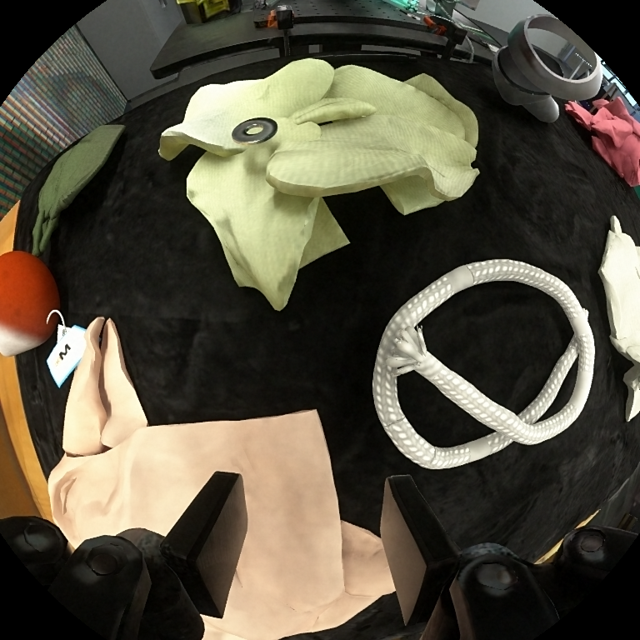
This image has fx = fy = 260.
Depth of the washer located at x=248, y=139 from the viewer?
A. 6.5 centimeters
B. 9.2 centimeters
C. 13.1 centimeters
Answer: B
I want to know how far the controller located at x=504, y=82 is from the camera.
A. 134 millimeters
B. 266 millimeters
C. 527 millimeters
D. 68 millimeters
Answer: A
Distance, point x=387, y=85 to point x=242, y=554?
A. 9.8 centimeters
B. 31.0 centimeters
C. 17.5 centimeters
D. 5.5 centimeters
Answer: B
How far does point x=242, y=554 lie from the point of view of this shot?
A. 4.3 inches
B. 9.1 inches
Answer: A
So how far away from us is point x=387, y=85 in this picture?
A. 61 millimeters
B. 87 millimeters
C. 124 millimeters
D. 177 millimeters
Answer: C
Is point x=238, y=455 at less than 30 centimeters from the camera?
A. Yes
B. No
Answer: A
